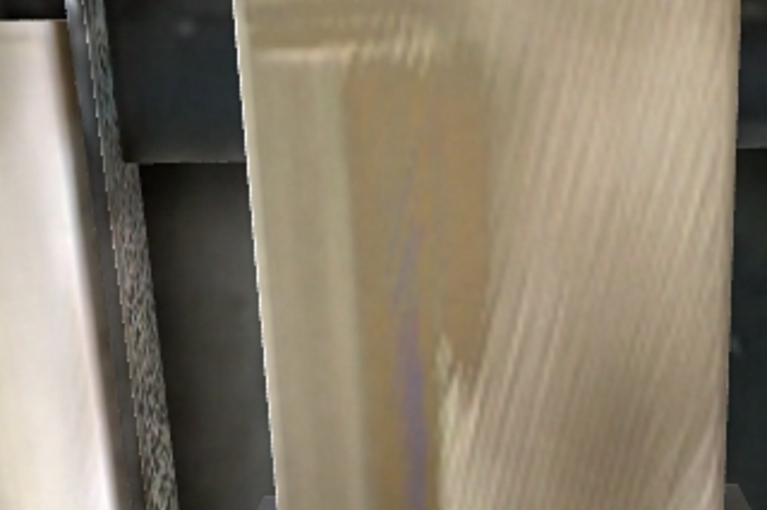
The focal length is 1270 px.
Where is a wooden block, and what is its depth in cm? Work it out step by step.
Pixel: (406, 142)
Edge pixels: (266, 384), (728, 376)
Size in pixels = √((728 - 266)² + (384 - 376)²) = 462 px
True size ≈ 4.4 cm
Depth = focal length · true size / size in pixels = 1270 · 4.4 / 462 = 12.1 cm
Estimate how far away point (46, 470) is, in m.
0.164
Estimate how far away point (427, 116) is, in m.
0.113
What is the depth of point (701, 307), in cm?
11.9
